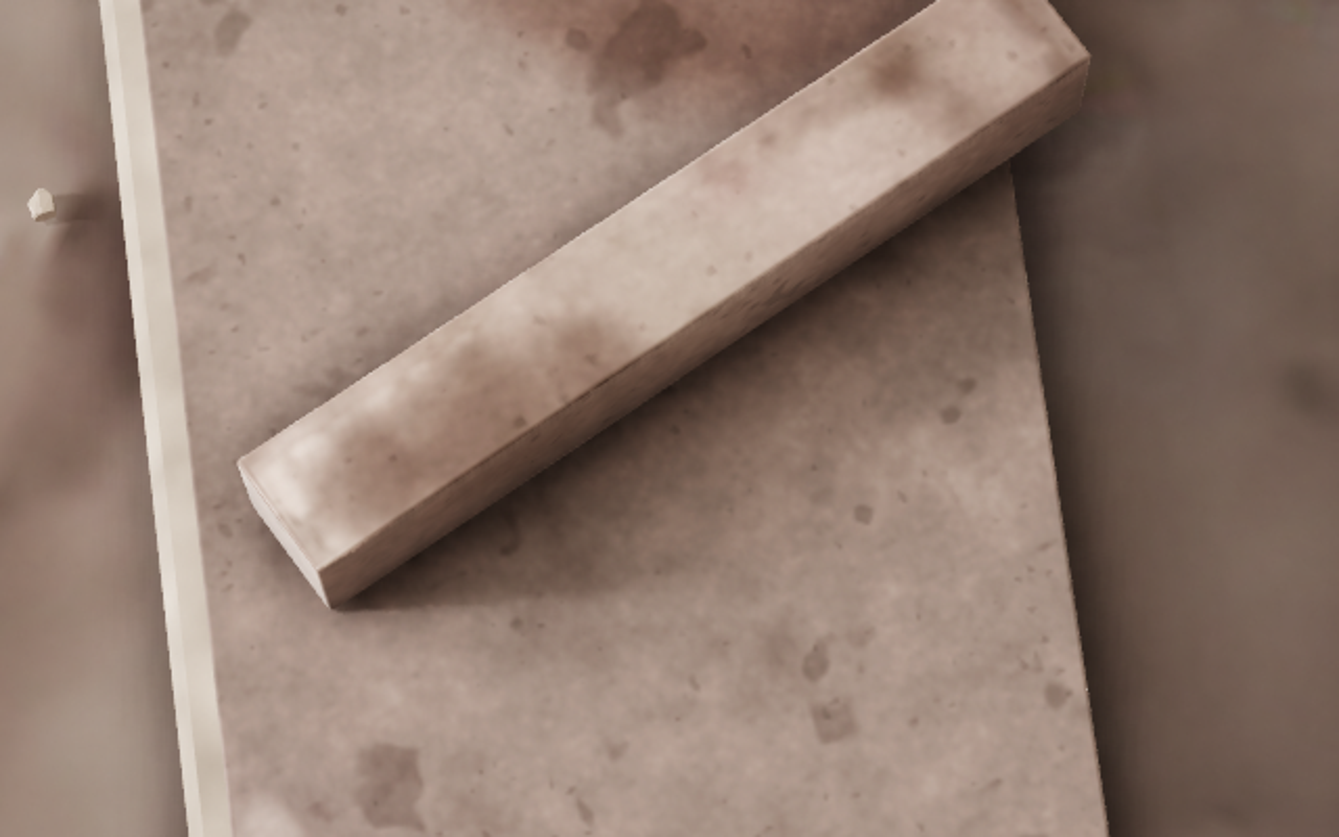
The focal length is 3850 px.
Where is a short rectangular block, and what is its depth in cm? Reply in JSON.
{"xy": [559, 312], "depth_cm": 42.9}
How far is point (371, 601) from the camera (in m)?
0.435
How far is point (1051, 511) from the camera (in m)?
0.437
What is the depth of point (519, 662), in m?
0.432
